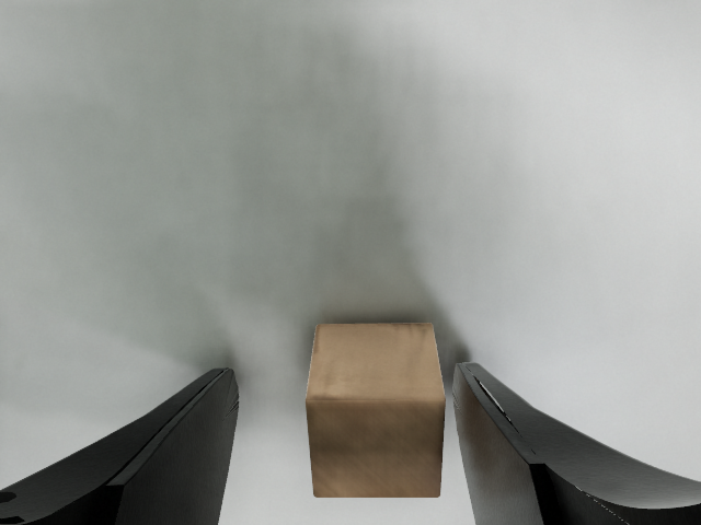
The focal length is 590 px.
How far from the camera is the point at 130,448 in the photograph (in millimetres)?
97

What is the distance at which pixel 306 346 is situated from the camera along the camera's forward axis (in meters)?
0.152

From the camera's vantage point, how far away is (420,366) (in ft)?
0.428

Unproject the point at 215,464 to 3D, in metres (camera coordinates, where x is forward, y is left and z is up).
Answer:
(0.132, 0.030, -0.045)

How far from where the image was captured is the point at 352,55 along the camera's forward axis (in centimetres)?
11.9

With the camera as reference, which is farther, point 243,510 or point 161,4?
point 243,510

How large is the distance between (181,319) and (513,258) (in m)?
0.083

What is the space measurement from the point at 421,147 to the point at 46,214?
8.7 centimetres

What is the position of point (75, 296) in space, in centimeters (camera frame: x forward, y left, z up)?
(14.7, 6.9, -0.9)

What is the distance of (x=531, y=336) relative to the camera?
14.8cm

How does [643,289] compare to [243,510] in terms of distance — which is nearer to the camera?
[643,289]

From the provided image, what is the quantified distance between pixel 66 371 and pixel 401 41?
120mm

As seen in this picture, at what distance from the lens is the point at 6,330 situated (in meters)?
0.152

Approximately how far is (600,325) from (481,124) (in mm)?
61

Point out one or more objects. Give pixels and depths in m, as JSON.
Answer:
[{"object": "small light brown cube", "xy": [348, 391], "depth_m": 0.124}]

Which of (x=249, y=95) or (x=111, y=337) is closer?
(x=249, y=95)

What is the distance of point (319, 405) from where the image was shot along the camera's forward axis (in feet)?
0.401

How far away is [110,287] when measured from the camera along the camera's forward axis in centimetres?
14.5
